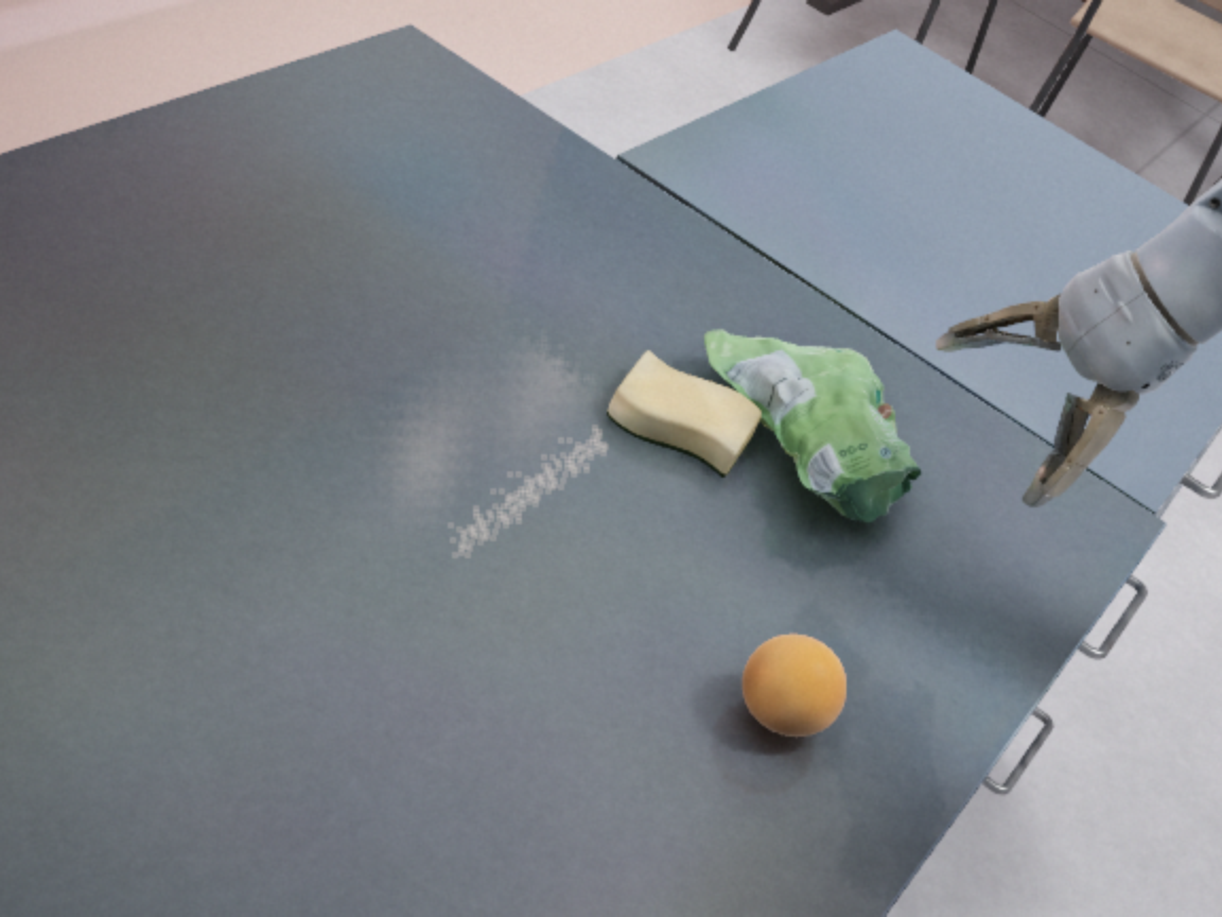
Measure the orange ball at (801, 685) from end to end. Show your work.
True size ≈ 6.7 cm
Edges: (743, 685), (845, 685)
Size in the image = 845 - 743 = 102 px
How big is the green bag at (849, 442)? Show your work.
True size ≈ 17.6 cm
Edges: (769, 337), (895, 501)
Size in the image = √((895 - 769)² + (501 - 337)²) = 207 px
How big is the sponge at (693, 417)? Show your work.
True size ≈ 10.9 cm
Edges: (620, 384), (748, 443)
Size in the image = √((748 - 620)² + (443 - 384)²) = 141 px
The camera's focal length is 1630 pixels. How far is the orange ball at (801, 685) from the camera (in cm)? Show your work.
Distance from the camera = focal length · true size / size in the image = 1630 · 6.7 / 102 = 107.1 cm
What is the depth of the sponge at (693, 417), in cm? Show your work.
Distance from the camera = focal length · true size / size in the image = 1630 · 10.9 / 141 = 126.0 cm
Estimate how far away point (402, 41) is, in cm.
160.0
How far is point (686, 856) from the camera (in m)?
0.99
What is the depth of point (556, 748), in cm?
101.7
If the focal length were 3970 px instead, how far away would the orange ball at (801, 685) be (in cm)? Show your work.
Distance from the camera = focal length · true size / size in the image = 3970 · 6.7 / 102 = 260.8 cm
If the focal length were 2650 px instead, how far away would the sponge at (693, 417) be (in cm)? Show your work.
Distance from the camera = focal length · true size / size in the image = 2650 · 10.9 / 141 = 204.9 cm
